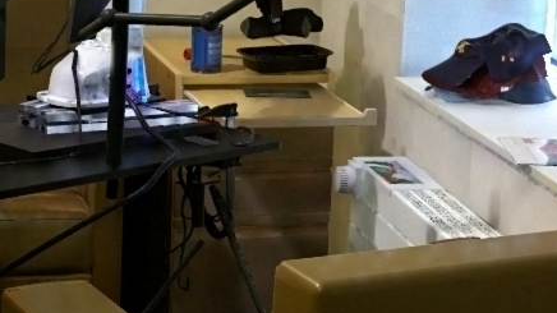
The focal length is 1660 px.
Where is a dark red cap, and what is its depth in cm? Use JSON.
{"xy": [479, 87], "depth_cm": 352.6}
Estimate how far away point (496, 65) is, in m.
3.53
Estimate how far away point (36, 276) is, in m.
3.71
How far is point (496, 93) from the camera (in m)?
3.53
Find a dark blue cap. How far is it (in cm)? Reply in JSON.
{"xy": [498, 51], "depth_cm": 352.9}
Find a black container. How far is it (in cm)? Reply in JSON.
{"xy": [265, 58], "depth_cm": 395.0}
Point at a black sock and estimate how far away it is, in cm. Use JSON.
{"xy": [297, 21], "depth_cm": 396.3}
